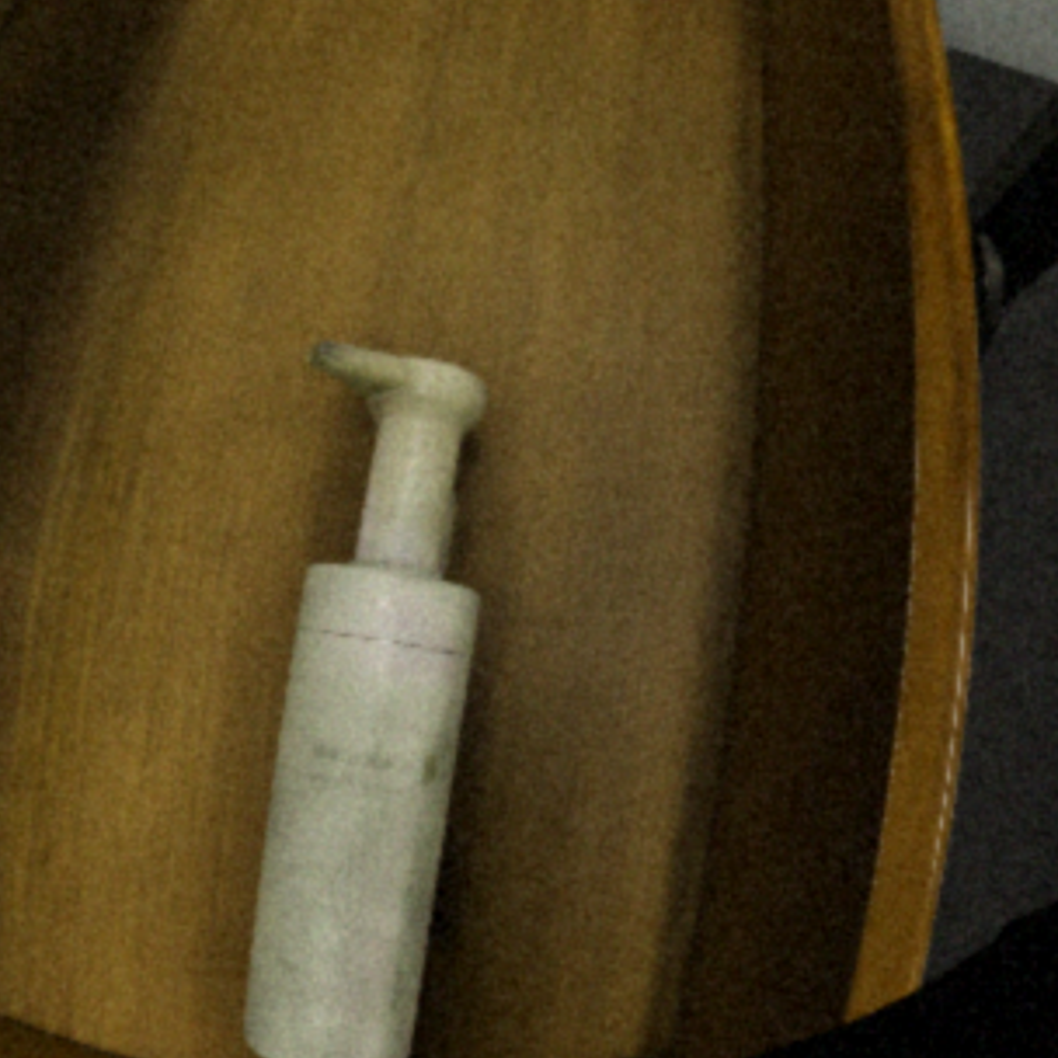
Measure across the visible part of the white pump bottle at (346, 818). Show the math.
True size ≈ 4.3 cm
Edge pixels: (269, 807), (444, 834)
Size in the image = √((444 - 269)² + (834 - 807)²) = 177 px
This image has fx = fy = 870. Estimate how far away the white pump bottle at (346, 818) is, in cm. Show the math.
Depth = focal length · true size / size in the image = 870 · 4.3 / 177 = 21.1 cm
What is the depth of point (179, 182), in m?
0.262
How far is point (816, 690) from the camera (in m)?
0.161
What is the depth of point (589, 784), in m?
0.235
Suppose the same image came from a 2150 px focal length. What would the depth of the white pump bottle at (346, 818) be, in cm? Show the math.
Depth = focal length · true size / size in the image = 2150 · 4.3 / 177 = 52.2 cm
